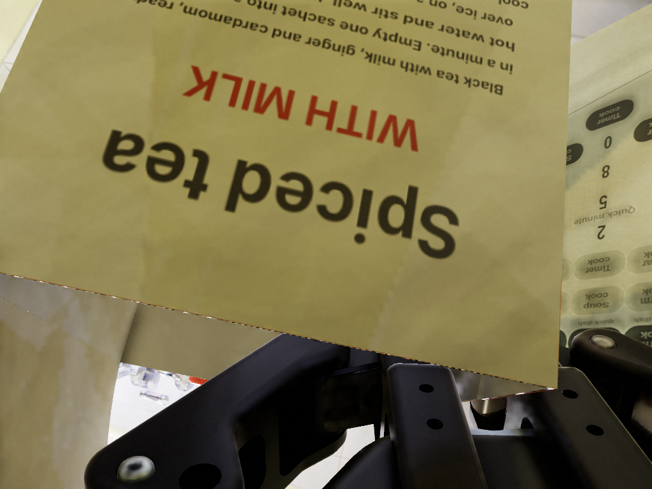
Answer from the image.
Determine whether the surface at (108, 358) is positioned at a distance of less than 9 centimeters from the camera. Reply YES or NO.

NO

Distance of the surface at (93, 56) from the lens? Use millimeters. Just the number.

91

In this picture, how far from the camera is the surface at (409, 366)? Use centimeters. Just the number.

9.8

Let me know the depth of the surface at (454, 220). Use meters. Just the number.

0.091

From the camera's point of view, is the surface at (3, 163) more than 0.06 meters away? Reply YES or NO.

YES

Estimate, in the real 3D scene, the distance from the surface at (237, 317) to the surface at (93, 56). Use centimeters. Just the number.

5.0

